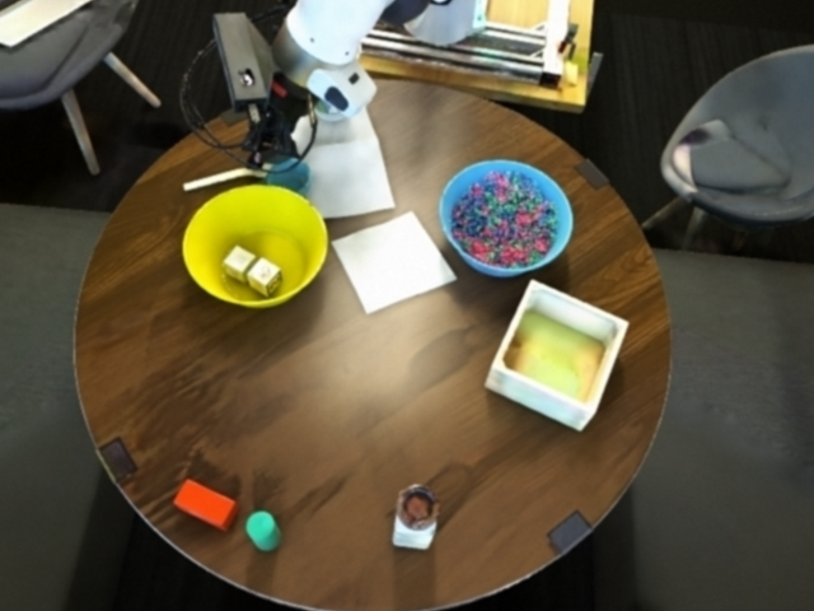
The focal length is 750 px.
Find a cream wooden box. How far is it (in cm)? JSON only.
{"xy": [532, 363], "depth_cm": 95.5}
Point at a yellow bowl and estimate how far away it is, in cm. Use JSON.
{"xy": [270, 217], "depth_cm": 100.1}
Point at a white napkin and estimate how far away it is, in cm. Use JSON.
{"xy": [373, 269], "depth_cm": 100.4}
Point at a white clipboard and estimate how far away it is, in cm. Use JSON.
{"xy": [45, 0], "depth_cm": 197.0}
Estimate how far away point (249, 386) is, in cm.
91.7
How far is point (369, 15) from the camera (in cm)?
82.2
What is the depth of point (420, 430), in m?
0.91
